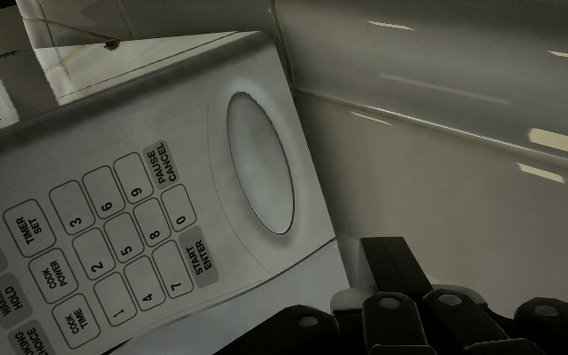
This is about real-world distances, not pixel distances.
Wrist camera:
Let me check the distance from point [153, 35] to point [196, 306].
Answer: About 0.200 m.
Can you tell how far point [153, 35] is from the camera?
Answer: About 0.360 m.
How much distance lies between point [401, 72] and point [95, 329], point to point?
Answer: About 0.148 m.
From the camera's point of view, which is nearer: point [42, 336] or point [196, 306]?
Answer: Point [42, 336].
